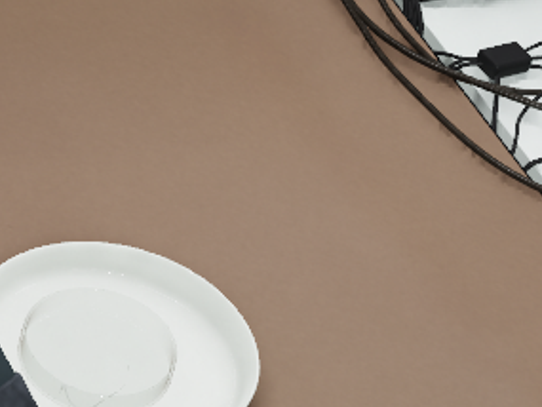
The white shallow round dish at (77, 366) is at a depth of 1.76 metres.
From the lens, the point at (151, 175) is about 1.93 metres away.
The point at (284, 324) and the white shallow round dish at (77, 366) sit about 0.16 metres from each other.
